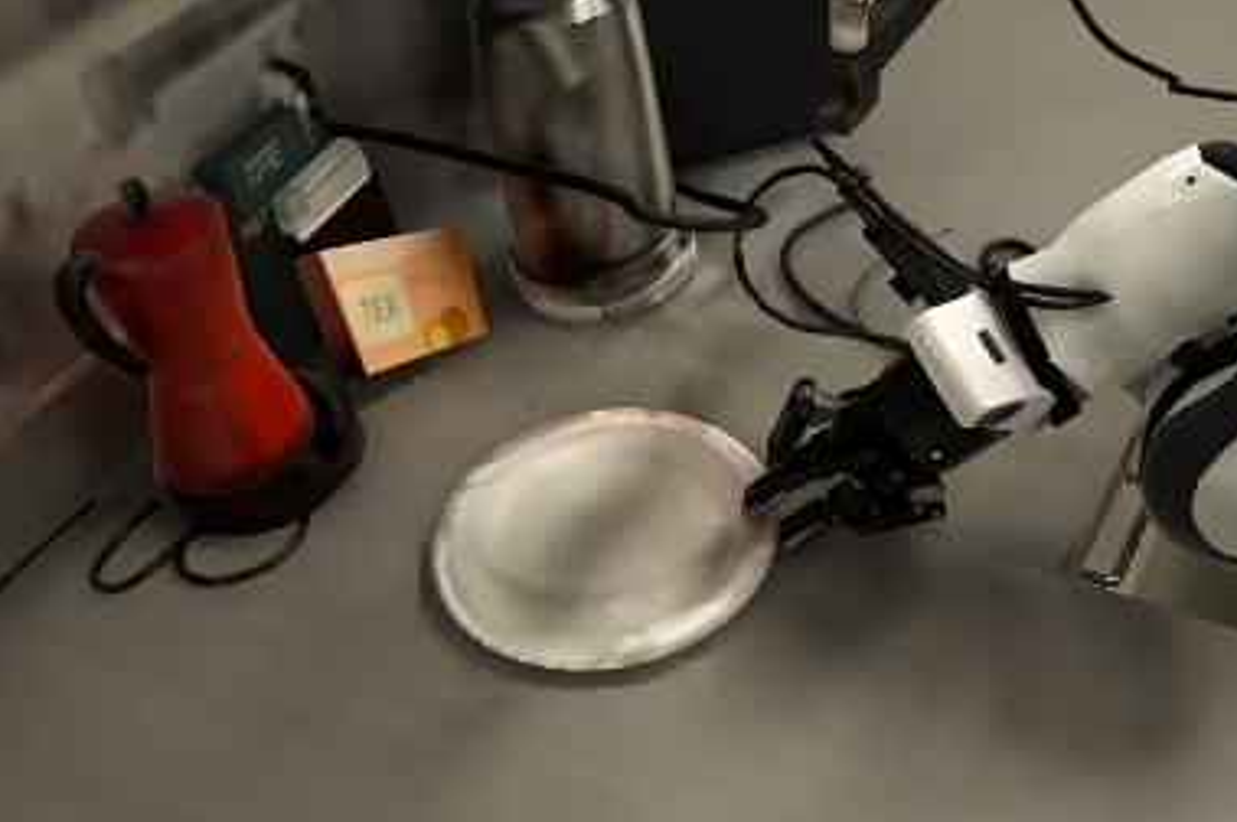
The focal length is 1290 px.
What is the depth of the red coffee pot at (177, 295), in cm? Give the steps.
Real size ≈ 20.5 cm
Edges: (113, 202), (243, 488)
Apparent size = √((243 − 113)² + (488 − 202)²) = 314 px
Distance from the camera = focal length × real size ÷ apparent size = 1290 × 20.5 ÷ 314 = 84.2 cm
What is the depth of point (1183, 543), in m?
0.639
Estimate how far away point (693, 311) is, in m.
1.049
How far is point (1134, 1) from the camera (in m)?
1.325
